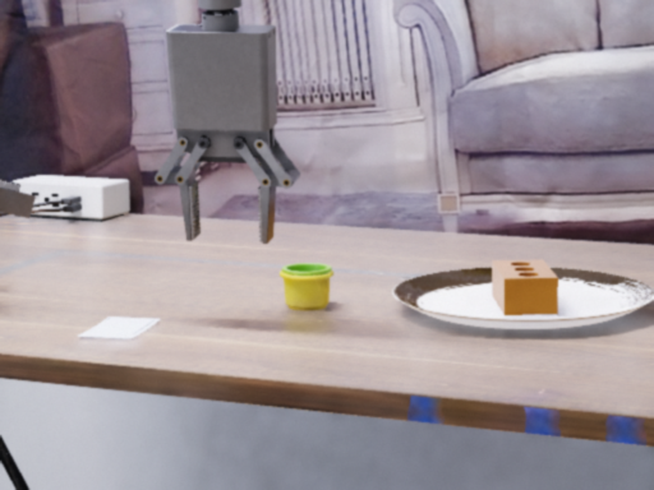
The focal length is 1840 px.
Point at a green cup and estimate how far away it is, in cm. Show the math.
Position in the image: (300, 269)
Opposite edges: (282, 269), (331, 269)
Size in pixels = 331 - 282 = 49 px
Actual size ≈ 5.0 cm
Depth = focal length · actual size / size in pixels = 1840 · 5.0 / 49 = 187.8 cm
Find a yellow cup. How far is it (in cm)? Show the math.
Position in the image: (313, 295)
Opposite edges: (285, 290), (329, 290)
Size in pixels = 329 - 285 = 44 px
Actual size ≈ 4.4 cm
Depth = focal length · actual size / size in pixels = 1840 · 4.4 / 44 = 184.0 cm
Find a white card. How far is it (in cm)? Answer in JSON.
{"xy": [129, 328], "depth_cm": 177.4}
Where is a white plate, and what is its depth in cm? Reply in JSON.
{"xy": [612, 300], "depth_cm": 185.3}
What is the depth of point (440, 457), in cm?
308.9
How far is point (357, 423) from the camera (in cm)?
314.4
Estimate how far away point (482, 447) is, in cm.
305.5
